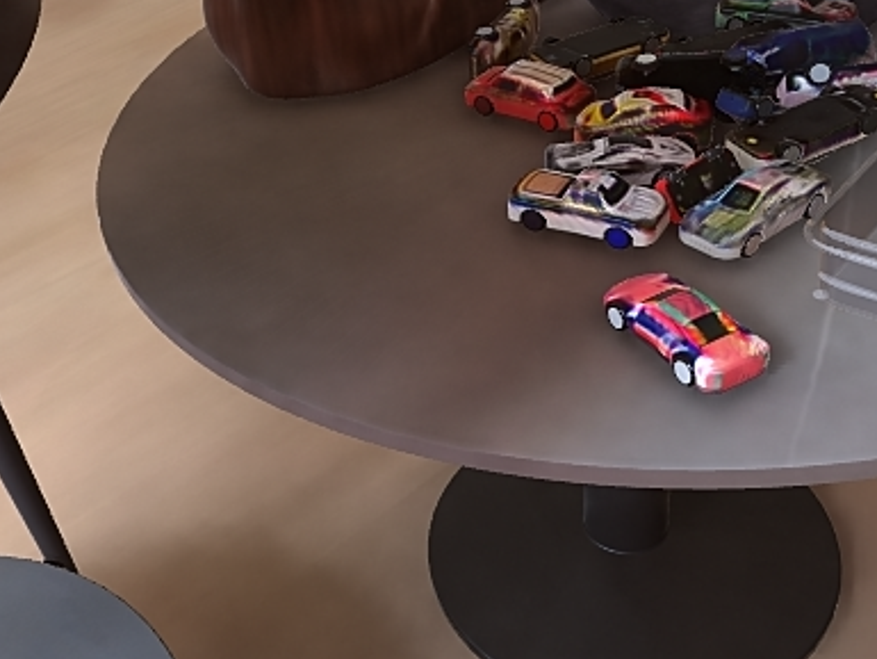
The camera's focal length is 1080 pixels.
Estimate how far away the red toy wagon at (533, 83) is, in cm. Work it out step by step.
Actual size ≈ 3.0 cm
Opposite edges: (524, 120), (539, 62)
Apparent size = √((539 − 524)² + (120 − 62)²) = 60 px
Distance from the camera = focal length × actual size ÷ apparent size = 1080 × 3.0 ÷ 60 = 54.0 cm
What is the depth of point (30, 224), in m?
1.36
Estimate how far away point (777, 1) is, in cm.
55.1
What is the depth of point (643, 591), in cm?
76.5
